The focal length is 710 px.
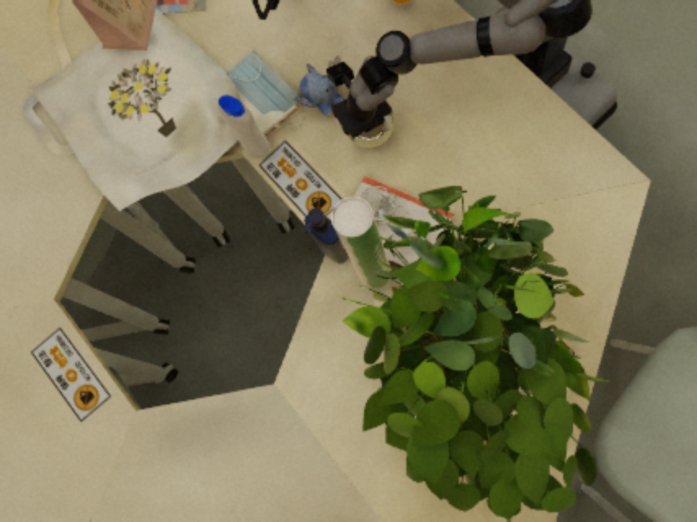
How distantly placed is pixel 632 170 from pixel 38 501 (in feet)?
4.635

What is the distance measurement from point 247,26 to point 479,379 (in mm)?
1055

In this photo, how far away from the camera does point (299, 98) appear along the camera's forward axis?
1552 millimetres

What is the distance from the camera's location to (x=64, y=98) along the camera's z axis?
169.9cm

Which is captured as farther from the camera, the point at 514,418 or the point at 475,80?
the point at 475,80

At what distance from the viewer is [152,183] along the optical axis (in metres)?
1.590

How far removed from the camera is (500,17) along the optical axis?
1.153 metres

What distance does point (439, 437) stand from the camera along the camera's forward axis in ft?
3.468

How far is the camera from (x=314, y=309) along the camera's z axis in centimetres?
150.5

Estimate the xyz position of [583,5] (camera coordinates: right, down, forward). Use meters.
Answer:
(0.368, -0.400, 1.112)

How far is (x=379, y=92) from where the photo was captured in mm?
1291

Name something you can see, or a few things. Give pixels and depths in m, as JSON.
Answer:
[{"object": "blue face mask", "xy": [271, 98], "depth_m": 1.632}, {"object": "green plant", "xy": [446, 325], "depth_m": 1.126}, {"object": "white printed card", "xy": [289, 176], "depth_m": 1.587}, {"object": "white tote bag", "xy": [150, 92], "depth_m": 1.683}]

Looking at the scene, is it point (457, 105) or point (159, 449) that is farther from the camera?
point (457, 105)

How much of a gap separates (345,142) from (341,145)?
0.010 m

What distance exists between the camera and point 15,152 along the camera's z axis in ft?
5.561

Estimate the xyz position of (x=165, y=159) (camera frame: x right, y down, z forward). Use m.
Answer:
(-0.415, -0.231, 1.625)

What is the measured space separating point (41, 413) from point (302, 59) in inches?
38.24

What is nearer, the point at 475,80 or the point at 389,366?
the point at 389,366
